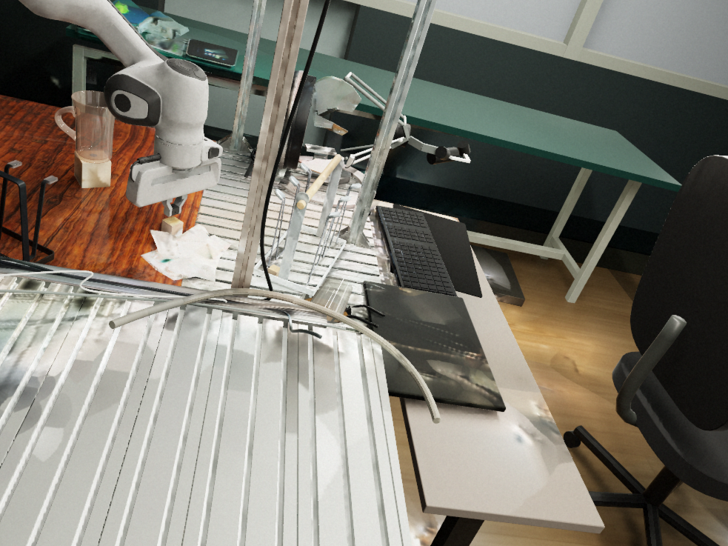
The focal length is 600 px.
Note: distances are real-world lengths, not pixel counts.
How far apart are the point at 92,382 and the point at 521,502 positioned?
24.45 inches

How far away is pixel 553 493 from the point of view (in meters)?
0.930

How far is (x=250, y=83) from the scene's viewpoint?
1.539m

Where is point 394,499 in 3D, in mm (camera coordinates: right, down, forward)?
(36, 272, 732)

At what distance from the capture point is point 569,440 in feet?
6.937

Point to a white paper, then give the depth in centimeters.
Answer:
(191, 254), 116.4 centimeters

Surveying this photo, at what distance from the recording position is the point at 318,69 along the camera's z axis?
8.285 ft

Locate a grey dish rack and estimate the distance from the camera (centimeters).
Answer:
(290,251), 112.0 centimeters

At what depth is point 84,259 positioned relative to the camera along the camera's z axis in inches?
41.87

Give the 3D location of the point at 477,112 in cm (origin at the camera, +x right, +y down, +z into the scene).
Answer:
(48.3, -68.7, 260.5)

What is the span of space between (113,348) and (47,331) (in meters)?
0.092

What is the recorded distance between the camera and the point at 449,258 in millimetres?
1466

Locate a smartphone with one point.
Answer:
(201, 56)

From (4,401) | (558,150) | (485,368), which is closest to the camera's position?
(4,401)

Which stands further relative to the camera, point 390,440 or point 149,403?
point 390,440

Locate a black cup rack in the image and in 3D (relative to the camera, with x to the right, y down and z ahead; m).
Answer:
(24,218), at (-0.538, -0.087, 0.933)

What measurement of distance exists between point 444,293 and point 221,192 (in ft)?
1.883

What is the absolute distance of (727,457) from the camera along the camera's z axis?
1.521 m

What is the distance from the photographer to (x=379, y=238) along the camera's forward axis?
4.794 feet

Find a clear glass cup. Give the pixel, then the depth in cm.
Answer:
(91,150), 122.1 cm

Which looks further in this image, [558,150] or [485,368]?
[558,150]

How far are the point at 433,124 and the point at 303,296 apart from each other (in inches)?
53.48
